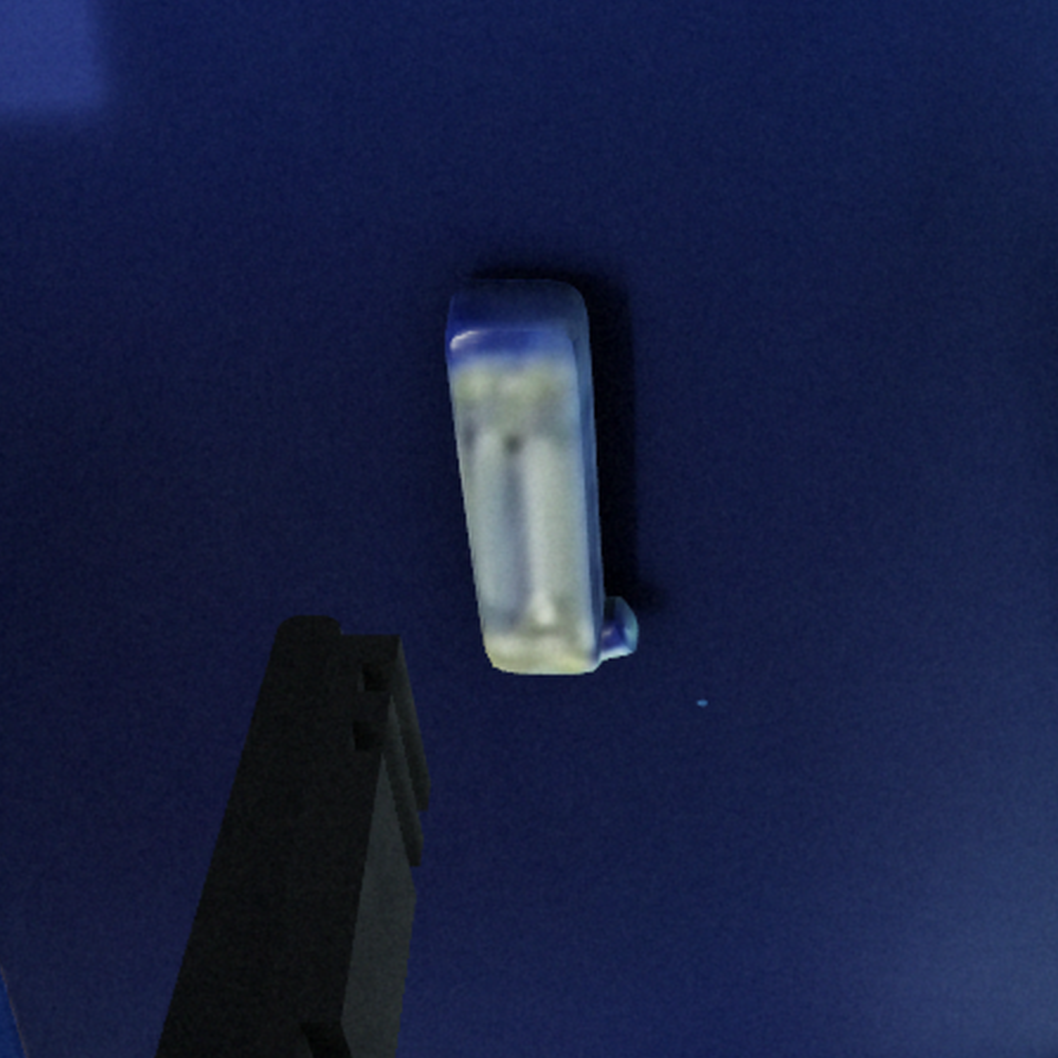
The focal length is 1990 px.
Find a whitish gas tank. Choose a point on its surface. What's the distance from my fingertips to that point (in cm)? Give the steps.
Where the fingertips would meet: at (742, 704), depth ≈ 12.3 cm
Whitish gas tank: at (514, 386), depth ≈ 20.7 cm
Ahead = object depth - fingertip depth = 20.7 - 12.3 = 8.4 cm
Right of the fingertips ≈ -2.4 cm
Down from the fingertips ≈ -1.8 cm
Straight-line distance = √(ahead² + right² + down²) = √(8.4² + (-2.4)² + (-1.8)²) = 8.9 cm
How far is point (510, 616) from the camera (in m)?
0.236
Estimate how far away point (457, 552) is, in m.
0.242
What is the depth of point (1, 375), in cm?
22.0
